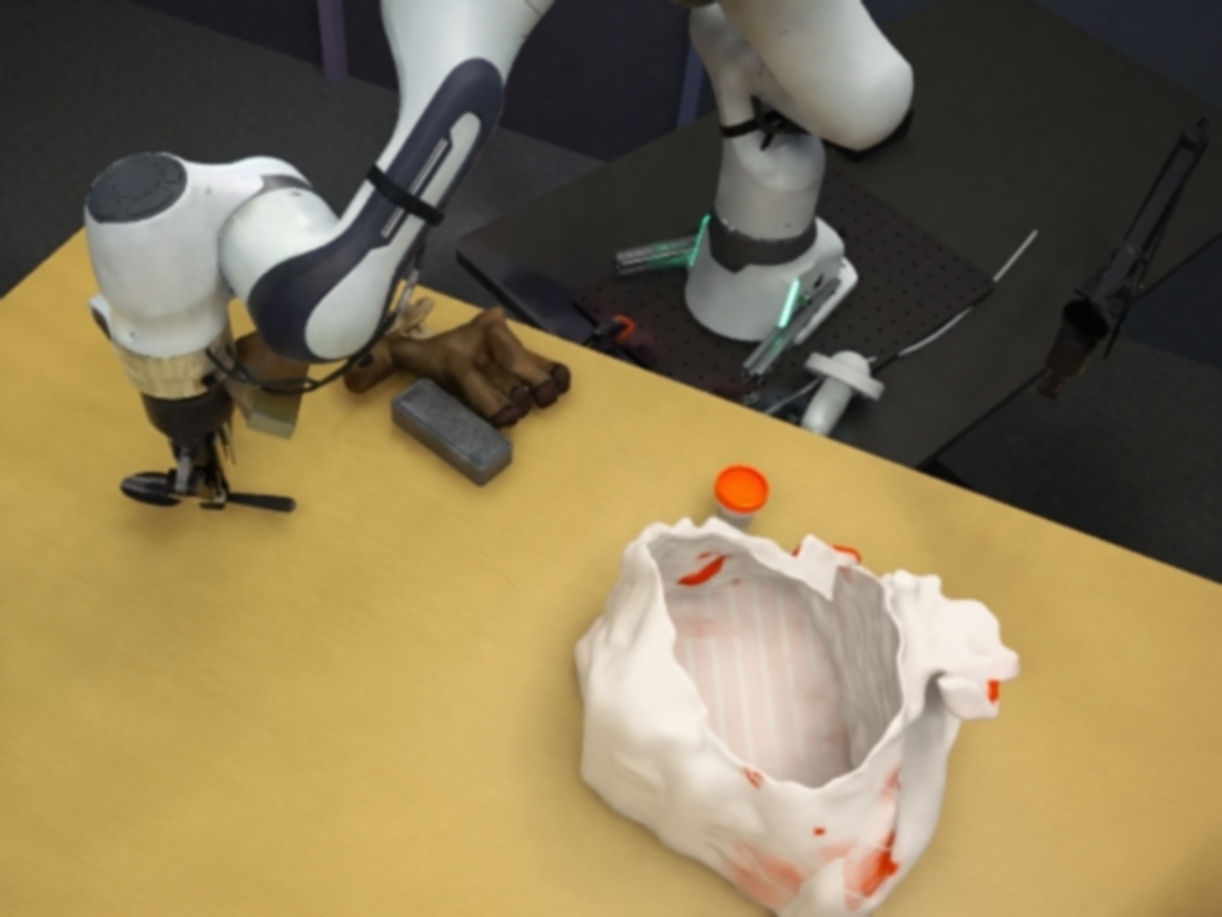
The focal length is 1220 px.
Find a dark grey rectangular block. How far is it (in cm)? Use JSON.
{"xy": [480, 449], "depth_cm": 118.1}
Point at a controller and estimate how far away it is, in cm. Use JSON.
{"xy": [852, 373], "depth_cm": 132.3}
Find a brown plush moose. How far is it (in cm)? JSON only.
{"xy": [474, 342], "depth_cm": 123.8}
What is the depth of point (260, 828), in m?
0.955
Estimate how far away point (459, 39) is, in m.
0.848
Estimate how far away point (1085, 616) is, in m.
1.157
